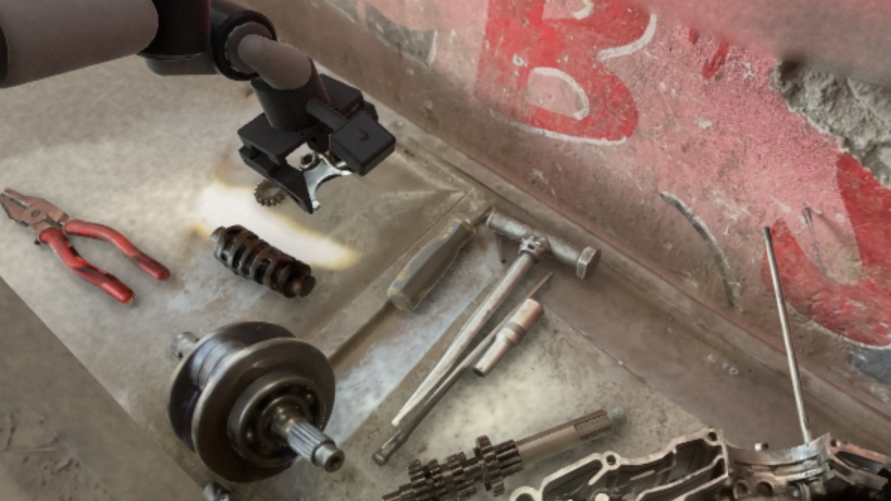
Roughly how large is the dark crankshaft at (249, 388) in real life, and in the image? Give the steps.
True size ≈ 12.9 cm
Endpoints: (241, 320), (261, 481)
Apparent size = √((261 - 241)² + (481 - 320)²) = 162 px
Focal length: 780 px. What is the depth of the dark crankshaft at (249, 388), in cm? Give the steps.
Distance = focal length × true size / apparent size = 780 × 12.9 / 162 = 62.1 cm
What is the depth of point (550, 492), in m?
0.556
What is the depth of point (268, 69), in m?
0.628
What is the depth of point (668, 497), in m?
0.561
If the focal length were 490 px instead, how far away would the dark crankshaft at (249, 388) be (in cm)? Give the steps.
Distance = focal length × true size / apparent size = 490 × 12.9 / 162 = 39.0 cm
